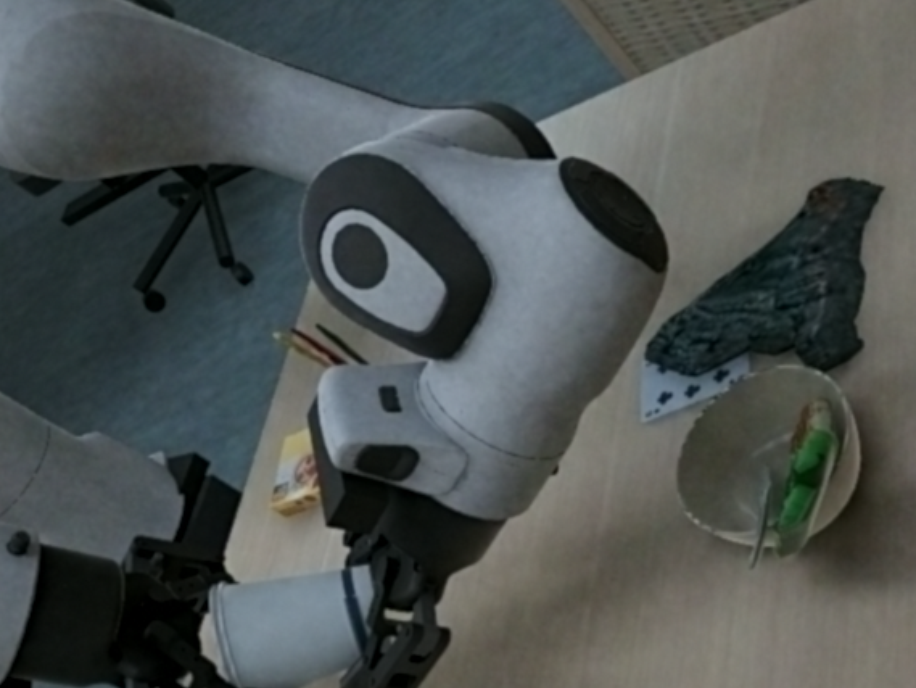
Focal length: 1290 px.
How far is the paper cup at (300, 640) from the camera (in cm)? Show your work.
Physical size ≈ 6.6 cm
Edge pixels: (293, 575), (306, 686)
Apparent size = √((306 - 293)² + (686 - 575)²) = 112 px
Distance from the camera = focal length · physical size / apparent size = 1290 · 6.6 / 112 = 76.0 cm
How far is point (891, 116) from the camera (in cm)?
90.3
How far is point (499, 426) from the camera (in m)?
0.649
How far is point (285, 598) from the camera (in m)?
0.751
